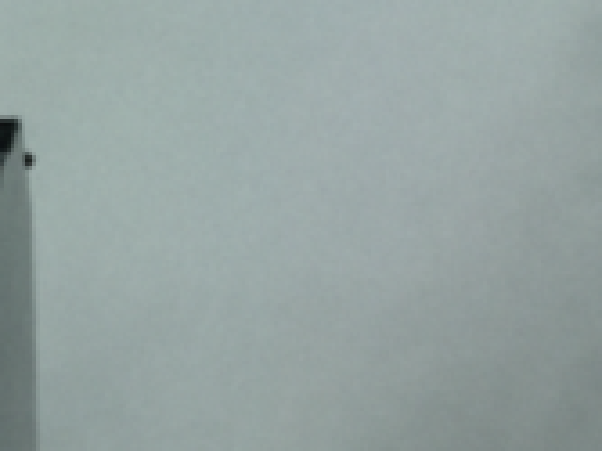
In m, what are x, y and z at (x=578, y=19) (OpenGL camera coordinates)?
(0.030, 0.022, -0.214)

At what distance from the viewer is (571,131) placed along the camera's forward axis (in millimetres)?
209

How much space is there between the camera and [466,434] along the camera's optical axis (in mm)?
194

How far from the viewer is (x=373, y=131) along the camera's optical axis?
0.21 meters

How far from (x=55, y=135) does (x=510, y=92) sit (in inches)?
1.92

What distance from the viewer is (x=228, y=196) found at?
0.663ft

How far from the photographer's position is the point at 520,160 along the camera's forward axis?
20.7cm

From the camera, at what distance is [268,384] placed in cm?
19.4

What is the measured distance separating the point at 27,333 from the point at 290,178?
108 mm

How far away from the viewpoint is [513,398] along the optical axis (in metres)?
0.20

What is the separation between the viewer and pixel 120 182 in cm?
20.2

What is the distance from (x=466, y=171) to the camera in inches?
8.10

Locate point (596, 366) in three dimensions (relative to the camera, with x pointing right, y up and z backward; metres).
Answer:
(0.030, -0.014, -0.198)

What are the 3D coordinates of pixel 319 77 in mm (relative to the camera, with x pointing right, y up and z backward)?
(2, 16, -209)
